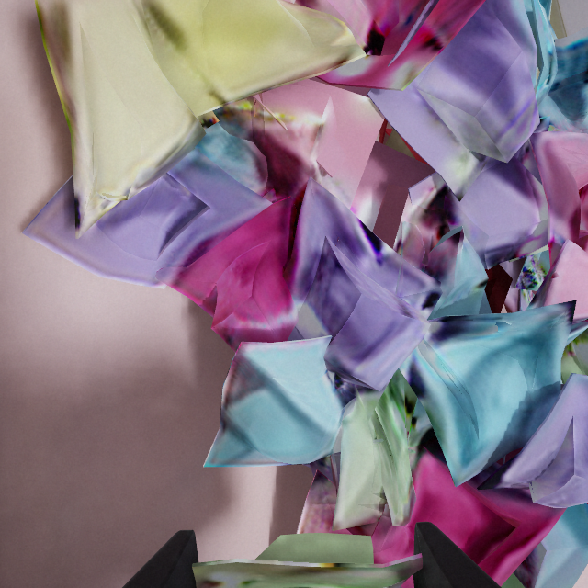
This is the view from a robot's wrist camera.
Could you estimate how far the spot at pixel (x=556, y=398) is from the camera in cm? Roughly is fine. Tell me briefly.
Estimated at 16 cm.
Estimate the distance that separates the spot at pixel (x=131, y=318) and the spot at pixel (x=189, y=426). Measure in cm. Roughly is fine. Tell me briefly.
About 4 cm, straight-line.
What's the camera's distance to the spot at pixel (x=192, y=50) in cm? Roughly is fine. Tell me briefly.
14 cm or so.
Distance of the spot at pixel (x=189, y=426) from the lens in cm? Roughly is fine. Answer in a sentence.
It's roughly 17 cm from the lens.
what is distance of the spot at pixel (x=390, y=501) to the camera
Measure in cm. Roughly is fine. Answer in a sentence.
It's 17 cm away.
I want to know how far the spot at pixel (x=17, y=559) is from the camera. Measure in cm. Roughly is fine. Answer in a sentence.
Its depth is about 14 cm.
Estimate, in the real 3D scene, the distance from the spot at pixel (x=192, y=50) to the spot at pixel (x=170, y=204). Measure in cm. Roughly is fine. Tell me briefly.
Roughly 4 cm in a straight line.
